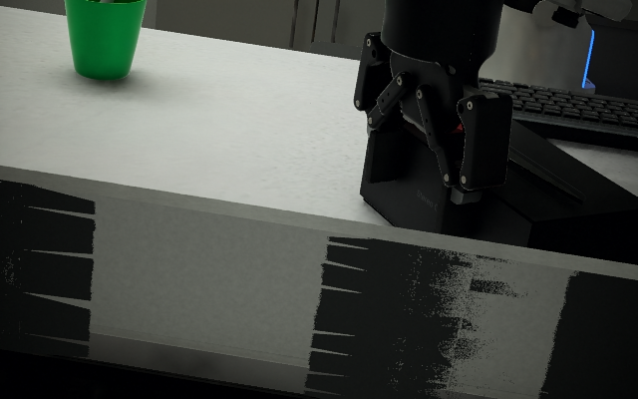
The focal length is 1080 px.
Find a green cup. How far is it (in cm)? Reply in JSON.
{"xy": [89, 21], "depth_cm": 98.2}
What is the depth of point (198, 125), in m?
0.946
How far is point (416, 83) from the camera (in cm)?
71.2
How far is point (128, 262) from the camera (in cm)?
59.9
